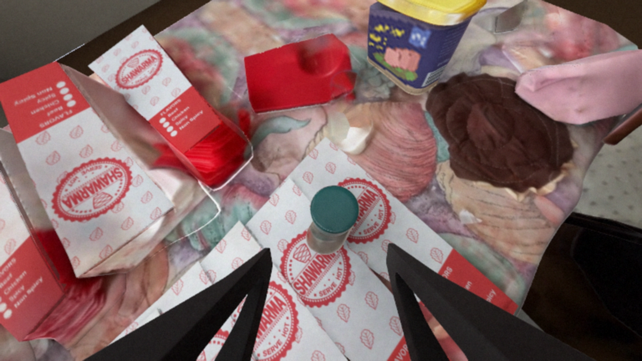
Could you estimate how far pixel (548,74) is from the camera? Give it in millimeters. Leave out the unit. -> 244
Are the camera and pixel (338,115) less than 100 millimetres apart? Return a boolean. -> False
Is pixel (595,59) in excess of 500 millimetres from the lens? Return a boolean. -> False
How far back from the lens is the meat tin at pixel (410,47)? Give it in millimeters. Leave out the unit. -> 235
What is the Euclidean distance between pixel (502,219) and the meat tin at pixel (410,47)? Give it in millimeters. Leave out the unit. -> 232
